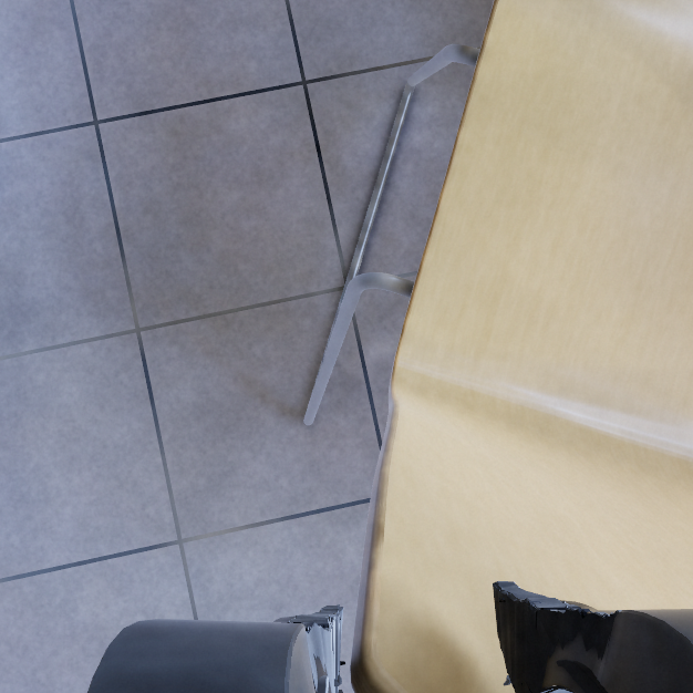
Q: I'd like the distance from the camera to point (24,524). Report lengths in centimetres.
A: It's 90.1 centimetres away.
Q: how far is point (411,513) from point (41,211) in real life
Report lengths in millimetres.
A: My estimate is 878 millimetres.
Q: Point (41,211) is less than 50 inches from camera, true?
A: yep
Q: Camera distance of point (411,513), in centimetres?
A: Somewhere near 20.2 centimetres.
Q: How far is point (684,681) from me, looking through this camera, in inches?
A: Depth: 2.7 inches.
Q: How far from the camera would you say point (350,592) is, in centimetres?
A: I'd say 91.3 centimetres.
